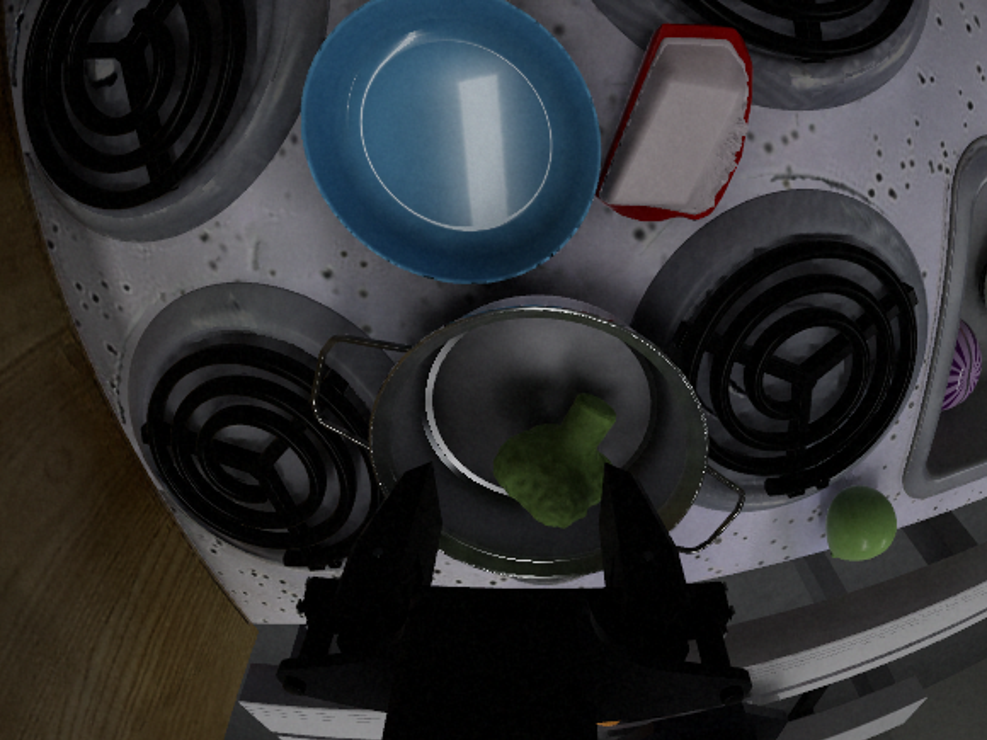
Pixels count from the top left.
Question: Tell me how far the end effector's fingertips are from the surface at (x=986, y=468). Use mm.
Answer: 269 millimetres

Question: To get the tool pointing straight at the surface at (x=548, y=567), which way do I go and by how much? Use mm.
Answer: Right 9 millimetres, down 39 millimetres

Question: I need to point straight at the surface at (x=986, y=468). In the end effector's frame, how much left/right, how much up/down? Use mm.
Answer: Right 261 millimetres, down 41 millimetres

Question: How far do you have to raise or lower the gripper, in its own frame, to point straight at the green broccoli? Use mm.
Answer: Up 9 millimetres

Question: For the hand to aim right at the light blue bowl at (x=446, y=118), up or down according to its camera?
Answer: Up

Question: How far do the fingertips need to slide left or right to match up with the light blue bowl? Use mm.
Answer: Left 20 millimetres

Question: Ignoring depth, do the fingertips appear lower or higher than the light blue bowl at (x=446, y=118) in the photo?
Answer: Lower

